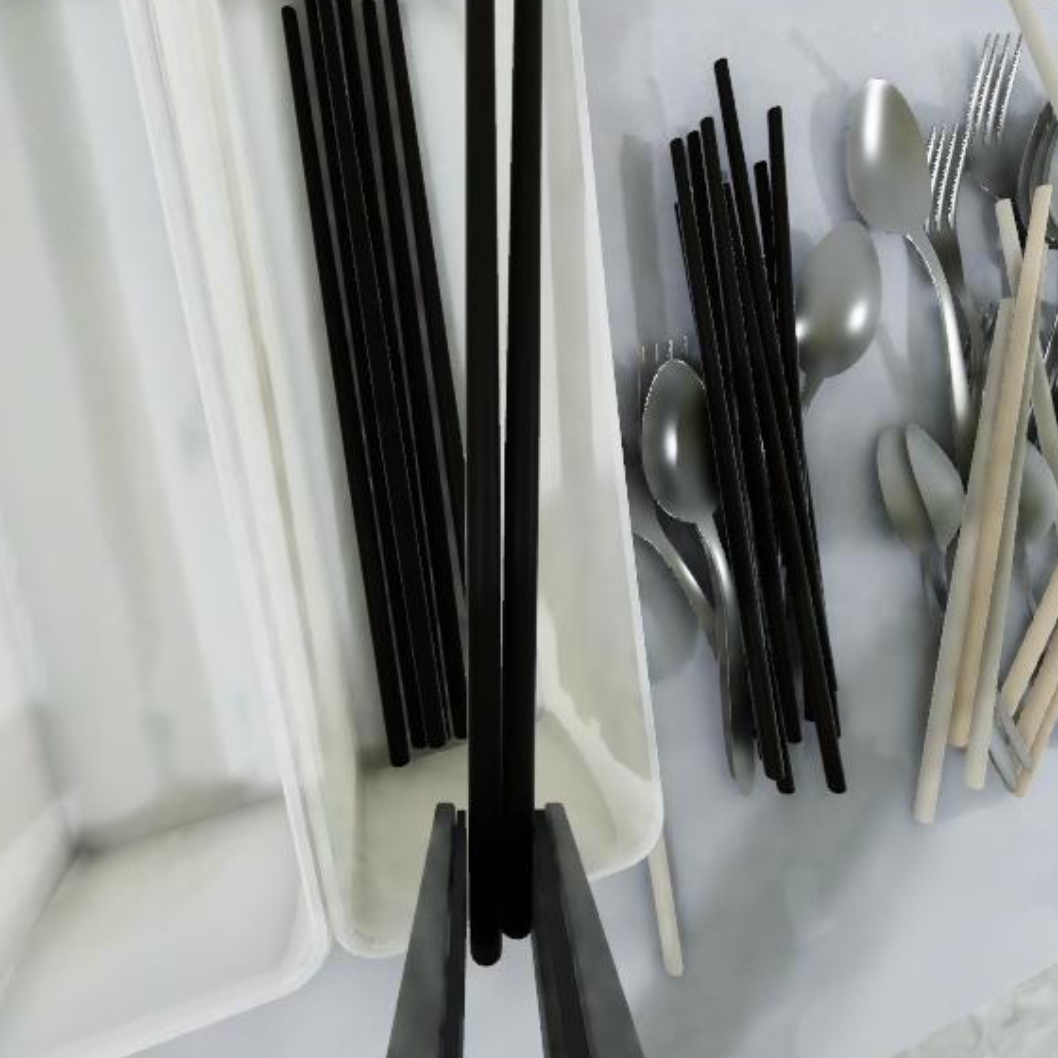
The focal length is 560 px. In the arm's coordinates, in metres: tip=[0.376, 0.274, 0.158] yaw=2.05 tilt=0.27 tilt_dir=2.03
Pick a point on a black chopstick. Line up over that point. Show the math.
Black chopstick: pixel (376, 624)
Spot straight below the gripper: (440, 724)
Gap right in the picture ≈ -0.020 m
Gap up in the picture ≈ 0.033 m
Picture right, in the arm's axes = (cos(yaw), sin(yaw)) = (cos(2.05), sin(2.05)) = (-0.461, 0.887)
Picture up, in the arm's axes = (-sin(yaw), cos(yaw)) = (-0.887, -0.461)
Move = gap right × picture right + gap up × picture up = -0.020 × (-0.461, 0.887) + 0.033 × (-0.887, -0.461) = (-0.020, -0.033) m
New position = tip + move = (0.376, 0.274) + (-0.020, -0.033) = (0.356, 0.241) m
Distance to move = √((-0.020)² + (-0.033)²) = 0.039 m
Lined up before moving (within 0.02 m)? 0.039 ≥ 0.02, so no
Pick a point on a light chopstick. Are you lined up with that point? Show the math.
Light chopstick: pixel (979, 730)
Spot straight below the gripper: (440, 724)
Gap right in the picture ≈ 0.248 m
Gap up in the picture ≈ -0.035 m
Picture right, in the arm's axes = (cos(yaw), sin(yaw)) = (cos(2.05), sin(2.05)) = (-0.461, 0.887)
Picture up, in the arm's axes = (-sin(yaw), cos(yaw)) = (-0.887, -0.461)
Move = gap right × picture right + gap up × picture up = 0.248 × (-0.461, 0.887) + (-0.035) × (-0.887, -0.461) = (-0.083, 0.236) m
New position = tip + move = (0.376, 0.274) + (-0.083, 0.236) = (0.293, 0.510) m
Distance to move = √((-0.083)² + 0.236²) = 0.250 m
Lined up (within 0.02 m)? 0.250 ≥ 0.02, so no
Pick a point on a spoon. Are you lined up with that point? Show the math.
Spoon: pixel (673, 441)
Spot straight below the gripper: (440, 724)
Gap right in the picture ≈ 0.091 m
Gap up in the picture ≈ 0.093 m
Picture right, in the arm's axes = (cos(yaw), sin(yaw)) = (cos(2.05), sin(2.05)) = (-0.461, 0.887)
Picture up, in the arm's axes = (-sin(yaw), cos(yaw)) = (-0.887, -0.461)
Move = gap right × picture right + gap up × picture up = 0.091 × (-0.461, 0.887) + 0.093 × (-0.887, -0.461) = (-0.124, 0.038) m
New position = tip + move = (0.376, 0.274) + (-0.124, 0.038) = (0.252, 0.312) m
Distance to move = √((-0.124)² + 0.038²) = 0.130 m
Lined up (within 0.02 m)? 0.130 ≥ 0.02, so no
